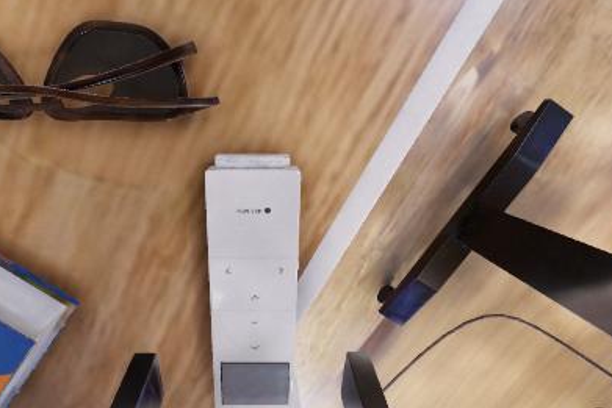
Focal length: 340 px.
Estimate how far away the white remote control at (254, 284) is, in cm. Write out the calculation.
Actual size ≈ 4.0 cm
Edge pixels: (210, 284), (297, 284)
Apparent size = 297 - 210 = 87 px
Depth = focal length · actual size / apparent size = 340 · 4.0 / 87 = 15.6 cm
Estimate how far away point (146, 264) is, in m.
0.171
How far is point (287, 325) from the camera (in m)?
0.164
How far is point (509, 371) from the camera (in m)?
1.073
